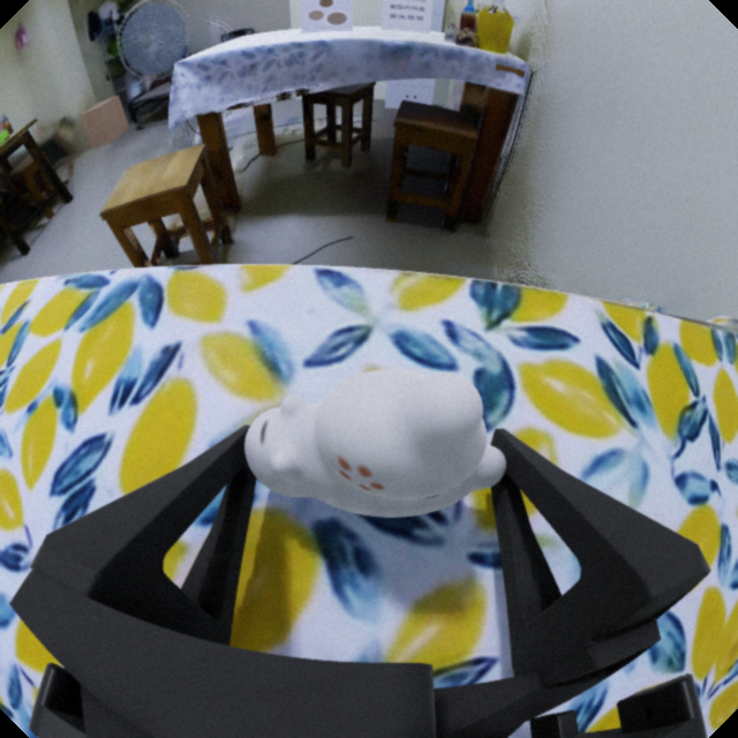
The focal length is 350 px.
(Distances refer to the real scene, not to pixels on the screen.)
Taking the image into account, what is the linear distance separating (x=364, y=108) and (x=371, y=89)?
0.401 feet

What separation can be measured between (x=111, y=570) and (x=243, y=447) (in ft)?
0.202

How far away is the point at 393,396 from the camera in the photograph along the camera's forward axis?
6.3 cm

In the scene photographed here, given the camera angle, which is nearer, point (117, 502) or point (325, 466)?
point (117, 502)

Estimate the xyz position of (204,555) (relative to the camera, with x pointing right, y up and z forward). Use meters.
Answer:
(-0.049, -0.056, 0.085)

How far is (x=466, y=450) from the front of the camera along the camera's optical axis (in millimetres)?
62

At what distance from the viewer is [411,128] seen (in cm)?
97.7

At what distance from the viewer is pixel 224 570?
3.26 inches

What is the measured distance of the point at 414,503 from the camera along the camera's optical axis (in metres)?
0.084

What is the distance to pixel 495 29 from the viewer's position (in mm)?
685

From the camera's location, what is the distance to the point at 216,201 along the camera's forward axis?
108.0 cm

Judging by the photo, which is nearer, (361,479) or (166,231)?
(361,479)

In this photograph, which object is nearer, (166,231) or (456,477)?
(456,477)

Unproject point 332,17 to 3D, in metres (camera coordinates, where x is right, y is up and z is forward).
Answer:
(-0.145, 1.397, 0.861)

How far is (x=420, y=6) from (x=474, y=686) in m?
1.796

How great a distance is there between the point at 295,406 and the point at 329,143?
1.830 m

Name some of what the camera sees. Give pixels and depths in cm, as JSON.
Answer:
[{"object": "wooden stool", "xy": [123, 209], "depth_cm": 74.4}, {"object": "small white animal figurine", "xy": [328, 451], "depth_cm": 6.8}]

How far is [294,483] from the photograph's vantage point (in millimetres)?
90
